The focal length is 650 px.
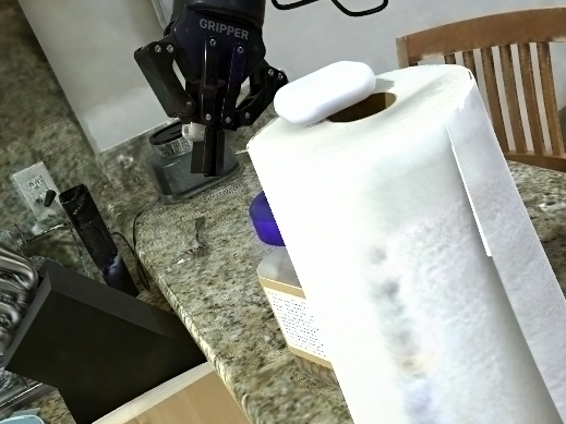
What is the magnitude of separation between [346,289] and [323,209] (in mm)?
52

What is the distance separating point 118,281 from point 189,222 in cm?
19.0

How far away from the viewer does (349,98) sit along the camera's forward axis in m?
0.371

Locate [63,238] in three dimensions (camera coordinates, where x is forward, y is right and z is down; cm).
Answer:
(140.4, -47.3, 5.6)

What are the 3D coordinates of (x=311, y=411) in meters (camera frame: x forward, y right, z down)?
(0.586, 0.026, 0.180)

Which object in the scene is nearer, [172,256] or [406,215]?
[406,215]

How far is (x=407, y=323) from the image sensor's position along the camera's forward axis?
35.2cm

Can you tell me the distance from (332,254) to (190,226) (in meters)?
0.780

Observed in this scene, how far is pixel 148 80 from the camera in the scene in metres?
0.501

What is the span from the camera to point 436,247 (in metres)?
0.337

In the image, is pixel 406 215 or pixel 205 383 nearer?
pixel 406 215

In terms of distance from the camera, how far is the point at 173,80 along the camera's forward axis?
488 mm

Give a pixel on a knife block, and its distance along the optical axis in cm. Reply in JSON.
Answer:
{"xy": [110, 329], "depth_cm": 84.0}

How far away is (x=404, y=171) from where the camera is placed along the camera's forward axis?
31.7cm

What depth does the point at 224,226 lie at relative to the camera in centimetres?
105.5

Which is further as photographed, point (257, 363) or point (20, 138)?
point (20, 138)

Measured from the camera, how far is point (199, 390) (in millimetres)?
838

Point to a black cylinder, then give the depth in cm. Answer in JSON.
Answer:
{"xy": [81, 213], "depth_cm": 113.7}

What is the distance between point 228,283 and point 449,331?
21.12 inches
